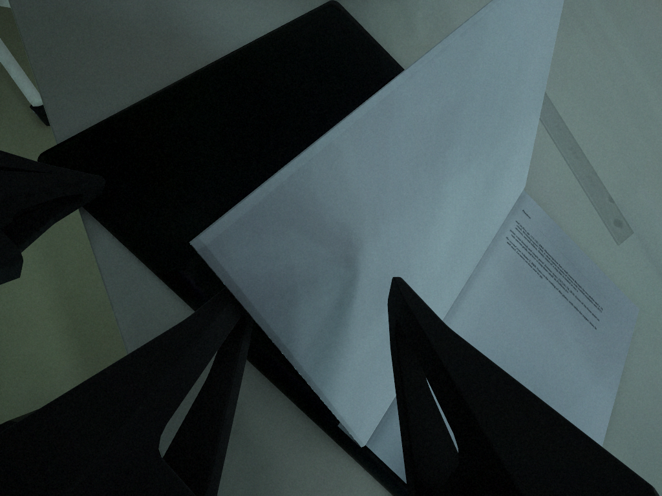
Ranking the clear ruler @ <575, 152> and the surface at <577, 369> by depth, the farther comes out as the clear ruler @ <575, 152>.
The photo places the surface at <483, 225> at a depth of 247 mm.
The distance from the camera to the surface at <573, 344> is 293 mm.
